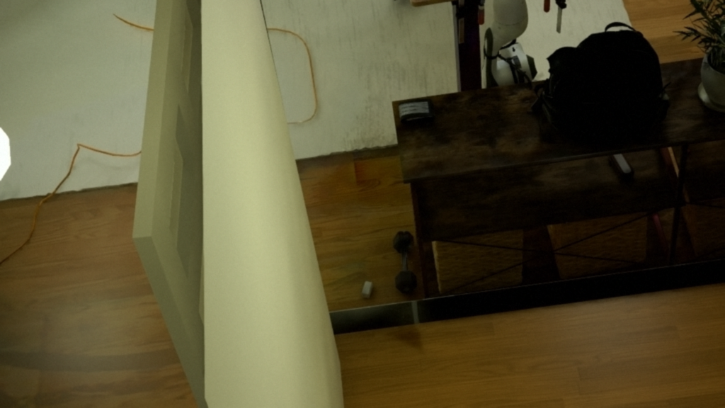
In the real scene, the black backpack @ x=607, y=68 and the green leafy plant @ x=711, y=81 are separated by 0.42 meters, point to point.
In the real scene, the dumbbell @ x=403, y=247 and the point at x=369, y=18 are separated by 1.32 meters, point to point.
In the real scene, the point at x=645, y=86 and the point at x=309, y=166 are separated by 1.70 meters, point to point.
